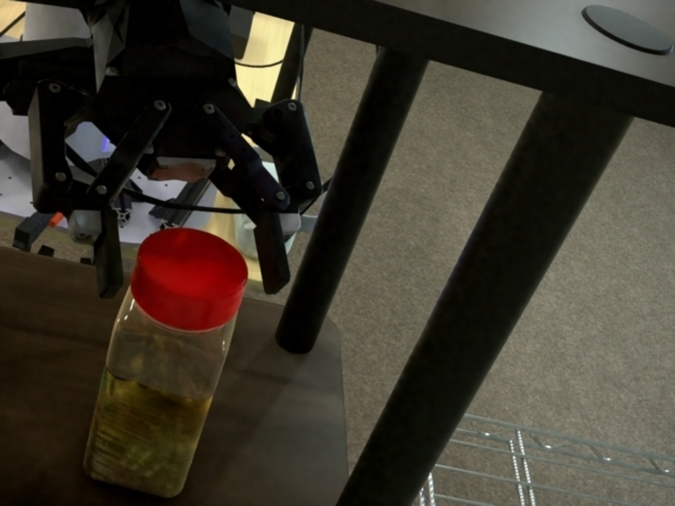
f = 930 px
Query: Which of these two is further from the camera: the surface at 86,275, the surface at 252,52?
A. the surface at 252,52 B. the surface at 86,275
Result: A
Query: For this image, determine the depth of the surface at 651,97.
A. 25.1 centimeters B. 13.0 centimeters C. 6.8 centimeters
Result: A
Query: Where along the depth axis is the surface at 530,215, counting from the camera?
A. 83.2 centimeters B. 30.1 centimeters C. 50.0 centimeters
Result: B
